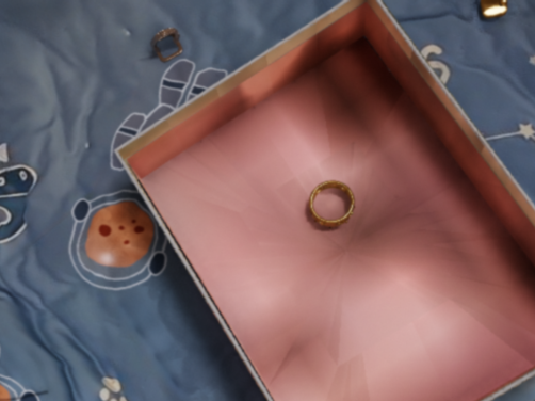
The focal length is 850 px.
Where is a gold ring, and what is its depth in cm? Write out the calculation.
Position in the image: (339, 183)
Edge pixels: (331, 180), (331, 227)
Apparent size = 227 - 180 = 47 px
Real size ≈ 2.4 cm
Distance = focal length × real size / apparent size = 850 × 2.4 / 47 = 43.4 cm
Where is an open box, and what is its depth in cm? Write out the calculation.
Position in the image: (376, 347)
Edge pixels: (219, 323), (495, 153)
Apparent size = √((495 - 219)² + (323 - 153)²) = 324 px
Real size ≈ 16.0 cm
Distance = focal length × real size / apparent size = 850 × 16.0 / 324 = 42.0 cm
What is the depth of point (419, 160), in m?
0.45
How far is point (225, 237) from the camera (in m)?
0.47
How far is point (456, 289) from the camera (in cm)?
43.7
